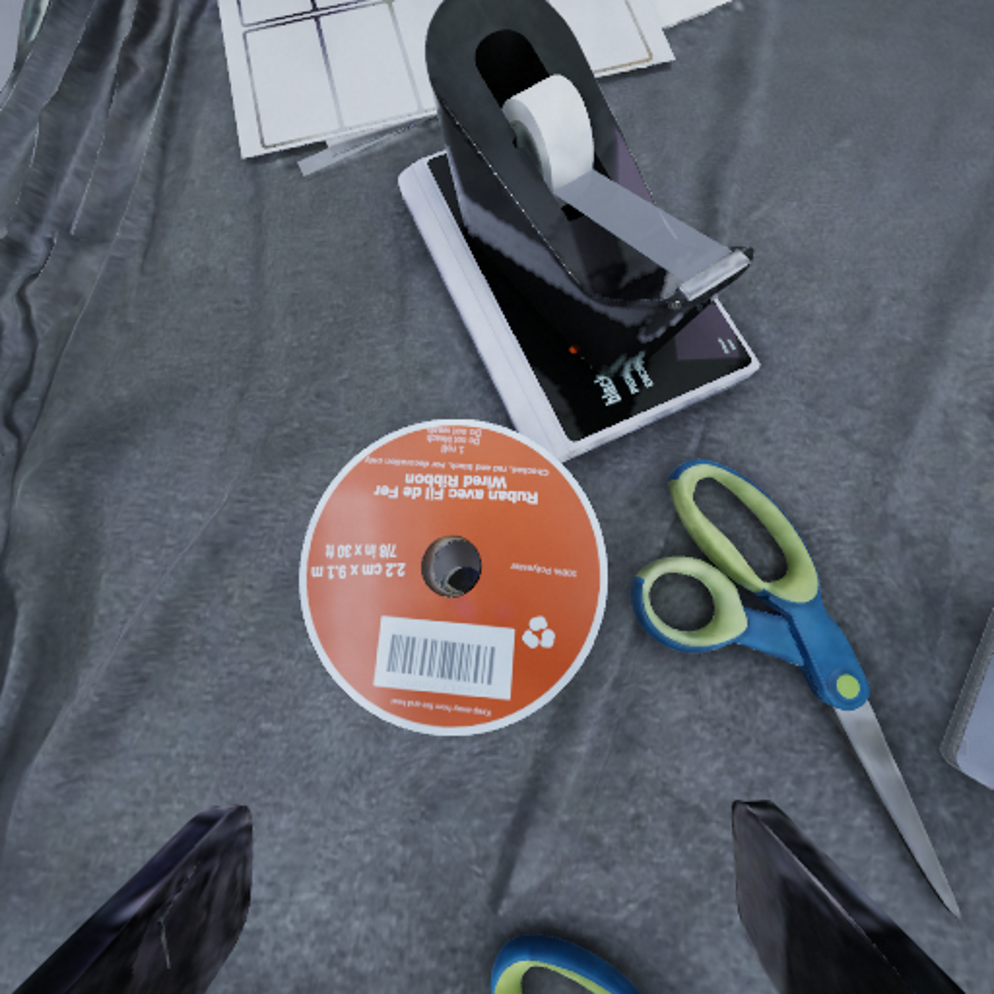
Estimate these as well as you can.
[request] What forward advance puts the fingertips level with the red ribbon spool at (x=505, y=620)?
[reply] 1.5 in
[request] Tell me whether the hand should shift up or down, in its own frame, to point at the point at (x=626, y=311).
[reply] Up
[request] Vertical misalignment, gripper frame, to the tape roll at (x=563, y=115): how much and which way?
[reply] 8.4 in up
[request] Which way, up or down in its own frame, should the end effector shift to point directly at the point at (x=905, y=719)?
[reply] Down
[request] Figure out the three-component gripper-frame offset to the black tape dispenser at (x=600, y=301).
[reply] 1.6 in right, 5.8 in up and 2.2 in forward
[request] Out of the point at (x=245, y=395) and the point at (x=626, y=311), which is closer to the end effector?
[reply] The point at (x=626, y=311)
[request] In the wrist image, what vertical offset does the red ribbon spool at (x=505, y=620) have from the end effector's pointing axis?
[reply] 1.2 in up
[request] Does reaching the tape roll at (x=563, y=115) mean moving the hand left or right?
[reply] Right
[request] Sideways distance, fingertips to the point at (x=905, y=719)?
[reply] 7.3 in right
